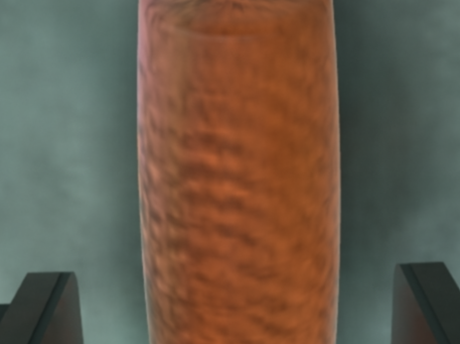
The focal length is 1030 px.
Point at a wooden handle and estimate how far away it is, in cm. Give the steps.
Location: (243, 335)
Edges: (142, 247), (339, 244)
Size in the image = sqrt((339 - 142)**2 + (247 - 244)**2) = 197 px
Actual size ~ 2.8 cm
Depth = focal length * actual size / size in the image = 1030 * 2.8 / 197 = 14.6 cm
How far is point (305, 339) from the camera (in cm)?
14.9
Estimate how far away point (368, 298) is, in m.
0.180
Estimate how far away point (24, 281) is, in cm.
14.9
